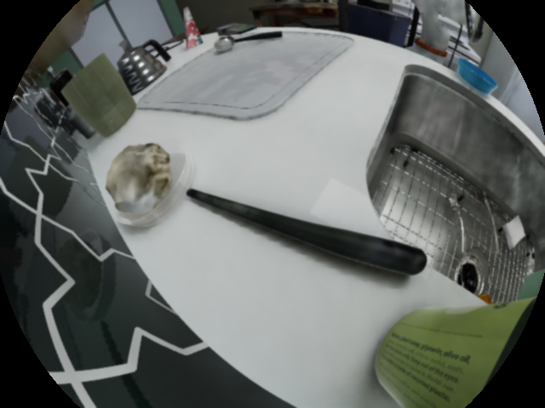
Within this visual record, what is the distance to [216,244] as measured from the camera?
5.75 inches

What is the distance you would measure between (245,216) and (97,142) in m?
0.438

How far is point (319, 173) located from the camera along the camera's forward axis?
6.29 inches

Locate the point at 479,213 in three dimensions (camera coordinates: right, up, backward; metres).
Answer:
(0.574, -0.027, -0.312)

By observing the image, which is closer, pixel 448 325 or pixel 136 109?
pixel 448 325

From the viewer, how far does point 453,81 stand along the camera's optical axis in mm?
218

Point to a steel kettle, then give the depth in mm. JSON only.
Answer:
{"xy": [137, 61], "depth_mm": 317}

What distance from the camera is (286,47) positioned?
1.020 ft

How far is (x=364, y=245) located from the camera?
0.351 feet

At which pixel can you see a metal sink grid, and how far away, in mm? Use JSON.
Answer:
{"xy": [392, 153], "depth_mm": 413}

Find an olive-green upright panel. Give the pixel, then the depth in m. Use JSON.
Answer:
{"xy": [115, 107], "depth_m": 0.249}

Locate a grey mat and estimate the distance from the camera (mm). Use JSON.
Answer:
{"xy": [219, 79], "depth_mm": 275}

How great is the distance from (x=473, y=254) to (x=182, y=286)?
0.589 metres

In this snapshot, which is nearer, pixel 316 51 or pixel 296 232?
pixel 296 232

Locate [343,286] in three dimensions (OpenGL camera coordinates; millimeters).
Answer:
(48, -56, -117)

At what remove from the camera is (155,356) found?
0.209 ft

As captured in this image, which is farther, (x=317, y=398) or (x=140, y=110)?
(x=140, y=110)

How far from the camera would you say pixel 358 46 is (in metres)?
0.294

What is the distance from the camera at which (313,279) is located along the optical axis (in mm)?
123

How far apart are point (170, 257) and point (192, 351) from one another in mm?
82

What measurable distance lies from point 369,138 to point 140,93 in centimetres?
51.7
